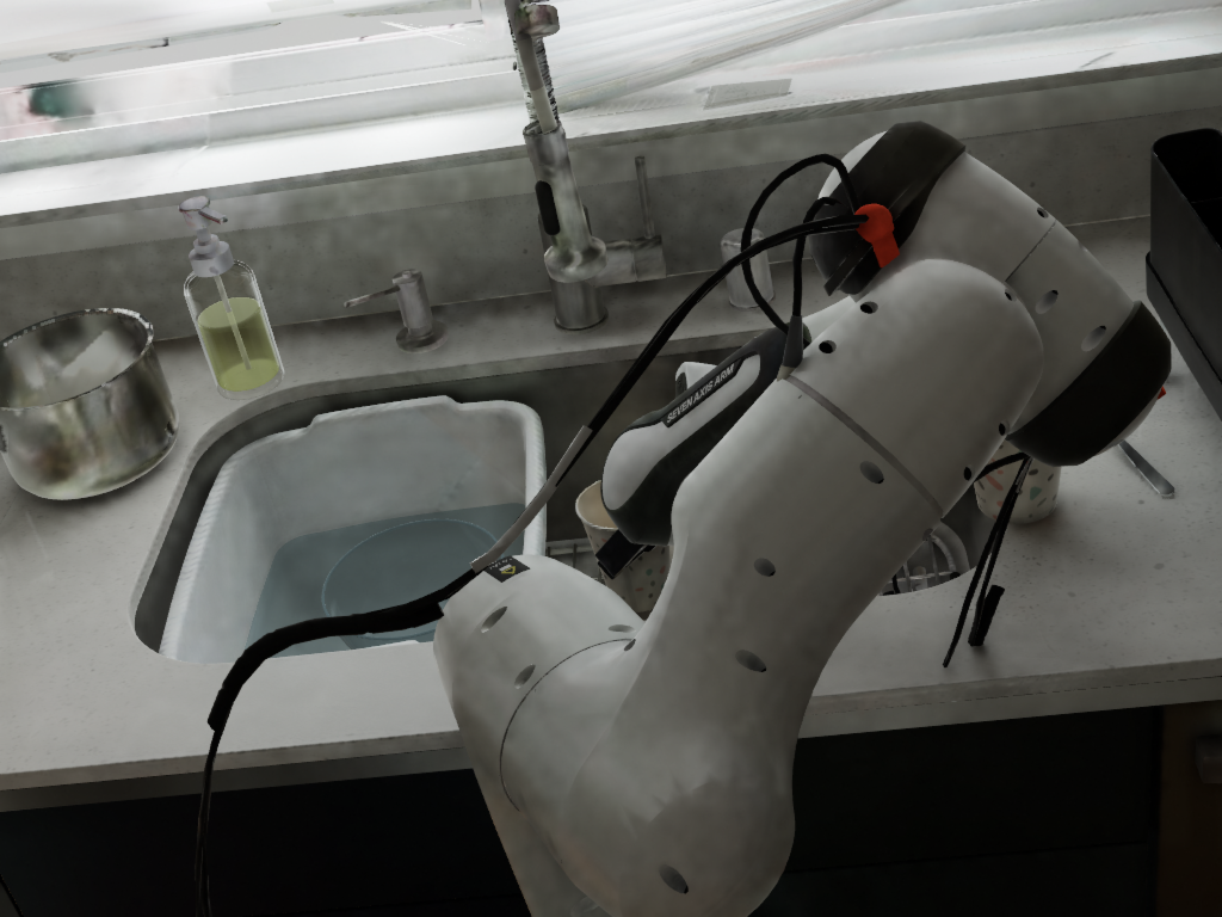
- How much is the width of the soap dispenser bottle seen at (x=232, y=306)?
- 0.07 m
- Next: overall length of the soap dispenser bottle seen at (x=232, y=306).
- 0.13 m
- At what distance from the camera does the steel pot seen at (x=62, y=425) appear?
- 1.40 m
